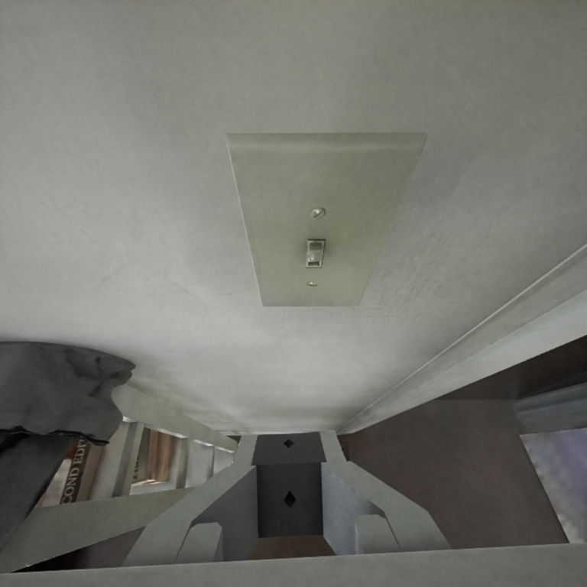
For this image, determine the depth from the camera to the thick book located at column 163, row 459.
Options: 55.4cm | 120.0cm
55.4cm

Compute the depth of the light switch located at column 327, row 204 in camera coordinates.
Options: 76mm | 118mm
118mm

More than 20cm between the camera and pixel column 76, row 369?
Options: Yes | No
Yes

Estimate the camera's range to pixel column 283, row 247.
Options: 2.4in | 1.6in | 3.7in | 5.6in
5.6in

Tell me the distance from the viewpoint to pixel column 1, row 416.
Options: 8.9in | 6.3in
8.9in

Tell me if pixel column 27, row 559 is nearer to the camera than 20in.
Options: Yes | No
Yes

